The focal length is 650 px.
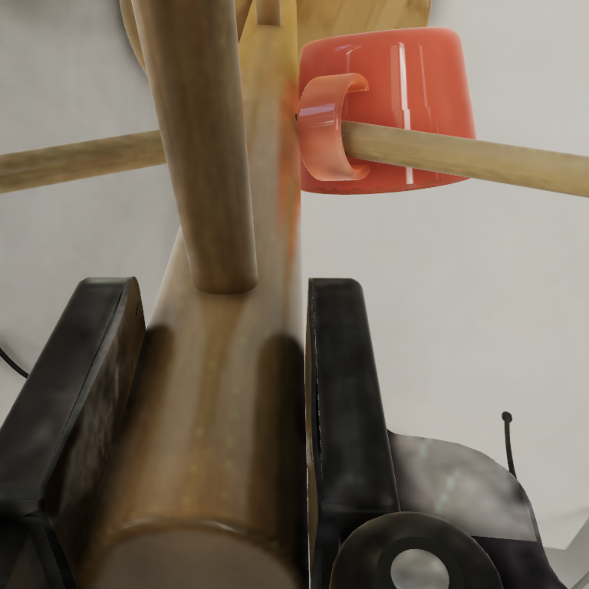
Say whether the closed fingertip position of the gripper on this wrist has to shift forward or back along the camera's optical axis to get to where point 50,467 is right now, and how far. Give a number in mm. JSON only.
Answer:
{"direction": "back", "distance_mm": 33}

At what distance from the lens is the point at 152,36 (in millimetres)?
55

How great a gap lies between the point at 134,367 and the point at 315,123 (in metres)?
0.097

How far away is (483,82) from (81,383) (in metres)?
0.365

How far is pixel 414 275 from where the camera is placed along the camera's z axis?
450mm

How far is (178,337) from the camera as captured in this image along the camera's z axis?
78 mm

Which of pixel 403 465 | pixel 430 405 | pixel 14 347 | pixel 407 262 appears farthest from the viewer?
pixel 430 405

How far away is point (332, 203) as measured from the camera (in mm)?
420

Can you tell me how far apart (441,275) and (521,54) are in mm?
150

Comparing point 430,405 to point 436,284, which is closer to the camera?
point 436,284

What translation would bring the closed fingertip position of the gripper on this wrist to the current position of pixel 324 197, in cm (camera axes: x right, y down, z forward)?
(2.9, -6.8, 32.9)

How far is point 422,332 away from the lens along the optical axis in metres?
0.477

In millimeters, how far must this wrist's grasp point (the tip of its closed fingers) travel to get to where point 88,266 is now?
380

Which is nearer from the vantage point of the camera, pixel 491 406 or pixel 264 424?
pixel 264 424

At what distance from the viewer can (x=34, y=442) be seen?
0.058m

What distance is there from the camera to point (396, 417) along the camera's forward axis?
523 mm

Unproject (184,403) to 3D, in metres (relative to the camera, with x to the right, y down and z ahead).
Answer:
(-0.011, 0.011, 0.067)

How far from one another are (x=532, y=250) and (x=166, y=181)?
24.7 centimetres

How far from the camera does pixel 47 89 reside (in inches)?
14.94

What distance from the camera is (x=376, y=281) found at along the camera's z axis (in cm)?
45.3

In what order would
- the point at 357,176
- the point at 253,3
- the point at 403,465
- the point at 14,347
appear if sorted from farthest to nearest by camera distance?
the point at 14,347 → the point at 253,3 → the point at 357,176 → the point at 403,465

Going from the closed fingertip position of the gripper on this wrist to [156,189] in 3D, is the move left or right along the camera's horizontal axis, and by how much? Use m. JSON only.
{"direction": "left", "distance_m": 0.078}

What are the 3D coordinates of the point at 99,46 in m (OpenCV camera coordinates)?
(-0.110, -0.140, 0.367)

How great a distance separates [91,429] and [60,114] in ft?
1.199

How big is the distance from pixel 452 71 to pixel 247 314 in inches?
4.92

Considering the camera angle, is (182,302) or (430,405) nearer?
(182,302)

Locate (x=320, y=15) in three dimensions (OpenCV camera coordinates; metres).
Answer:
(0.014, -0.148, 0.345)
